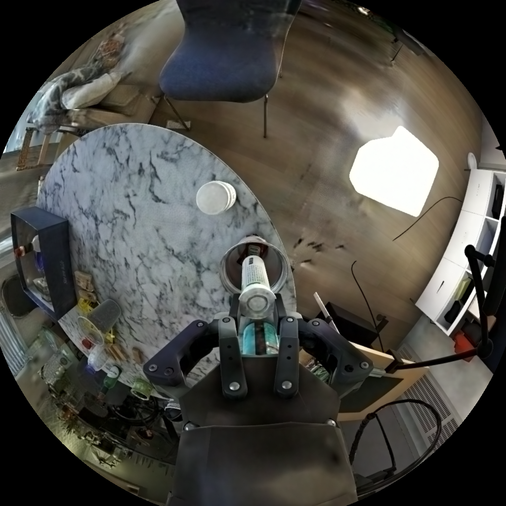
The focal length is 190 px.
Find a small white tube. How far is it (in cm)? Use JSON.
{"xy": [254, 263], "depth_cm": 21.1}
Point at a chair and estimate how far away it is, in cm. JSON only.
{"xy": [218, 62], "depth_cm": 44.2}
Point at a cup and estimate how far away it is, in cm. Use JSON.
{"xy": [105, 319], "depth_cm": 35.2}
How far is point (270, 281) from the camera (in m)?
0.29
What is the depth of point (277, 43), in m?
0.40
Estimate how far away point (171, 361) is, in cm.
8.6
